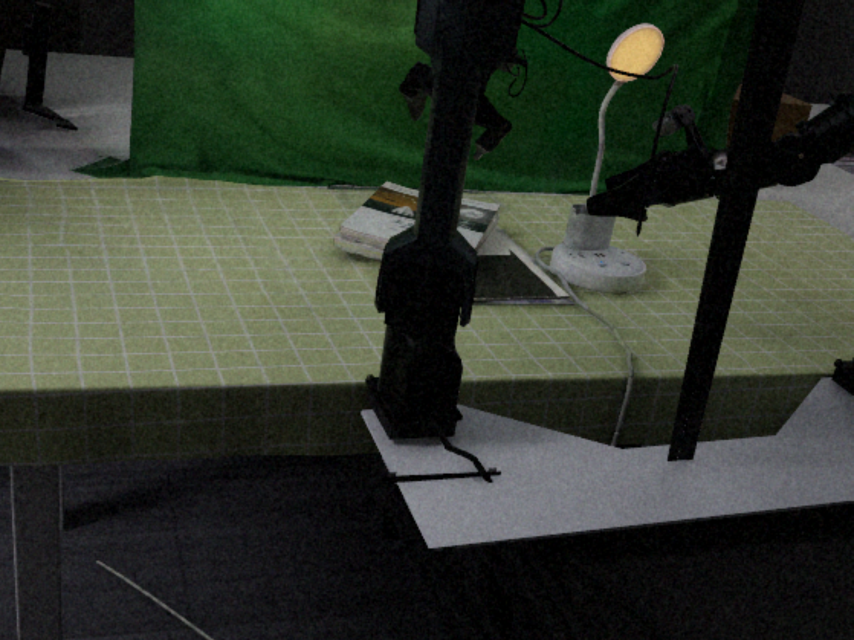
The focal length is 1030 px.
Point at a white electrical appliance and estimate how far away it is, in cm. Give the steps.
Pixel: (595, 269)
Edges: (563, 237), (645, 271)
Size in the image = sqrt((645 - 563)^2 + (271 - 237)^2) = 89 px
Actual size: about 12.9 cm
Distance = focal length * actual size / size in the image = 1030 * 12.9 / 89 = 149.3 cm
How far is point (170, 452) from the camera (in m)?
1.10
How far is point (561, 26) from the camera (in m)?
1.72
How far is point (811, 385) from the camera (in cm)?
129.7
